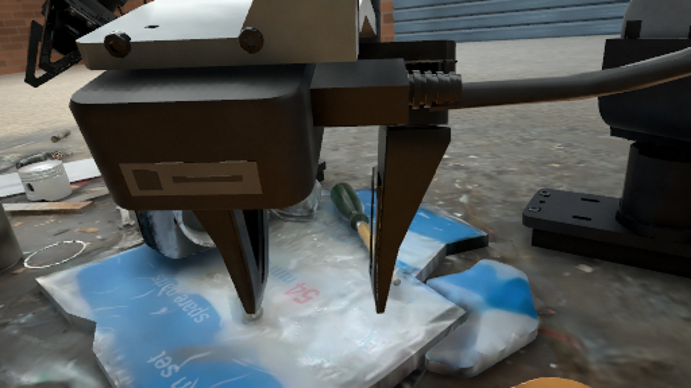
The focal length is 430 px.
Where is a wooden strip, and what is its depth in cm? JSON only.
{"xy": [15, 210], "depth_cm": 55.4}
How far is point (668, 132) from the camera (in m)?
0.281
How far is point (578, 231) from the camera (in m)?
0.344
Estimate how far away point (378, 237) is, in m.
0.156
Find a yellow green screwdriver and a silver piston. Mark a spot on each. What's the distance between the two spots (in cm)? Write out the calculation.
Yellow green screwdriver: pixel (343, 204), depth ≈ 41.8 cm
Silver piston: pixel (58, 186), depth ≈ 60.2 cm
Gap across the image ≈ 39.9 cm
Depth gap = 60.2 − 41.8 = 18.4 cm
Straight-line distance = √(gap across the image² + depth gap²) = √(39.9² + 18.4²) = 43.9 cm
